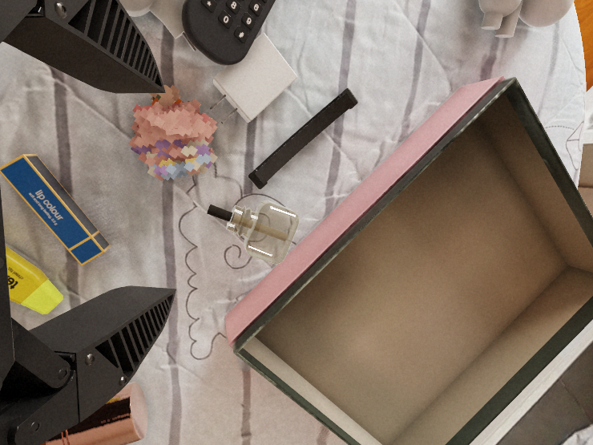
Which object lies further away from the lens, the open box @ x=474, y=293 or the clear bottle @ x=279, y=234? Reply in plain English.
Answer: Looks like the open box.
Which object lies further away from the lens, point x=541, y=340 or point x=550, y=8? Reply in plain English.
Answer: Looks like point x=541, y=340.
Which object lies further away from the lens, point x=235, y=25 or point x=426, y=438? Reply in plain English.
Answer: Looks like point x=426, y=438.
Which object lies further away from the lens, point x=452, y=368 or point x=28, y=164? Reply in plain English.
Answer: Looks like point x=452, y=368.
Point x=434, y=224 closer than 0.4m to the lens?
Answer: Yes
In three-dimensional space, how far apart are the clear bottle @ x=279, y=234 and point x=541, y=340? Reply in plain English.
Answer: Just about 0.284m.
